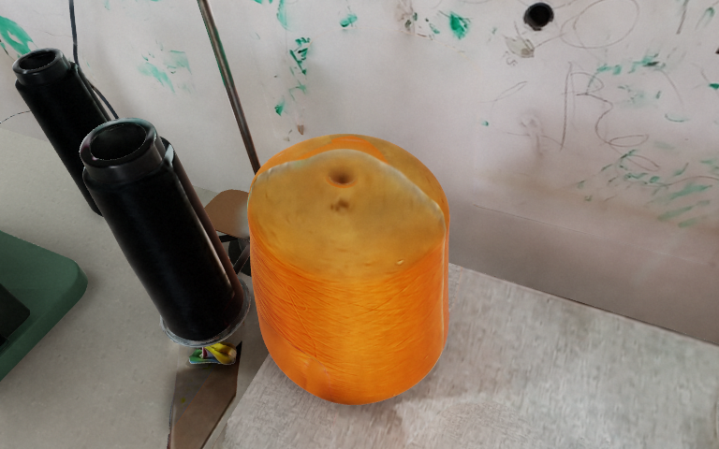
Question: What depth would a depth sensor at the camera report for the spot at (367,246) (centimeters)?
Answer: About 25.7 centimetres from the camera.

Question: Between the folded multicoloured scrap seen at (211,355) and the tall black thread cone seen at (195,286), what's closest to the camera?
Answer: Going with the tall black thread cone.

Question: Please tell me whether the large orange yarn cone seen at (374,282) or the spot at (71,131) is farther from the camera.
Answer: The spot at (71,131) is the more distant one.

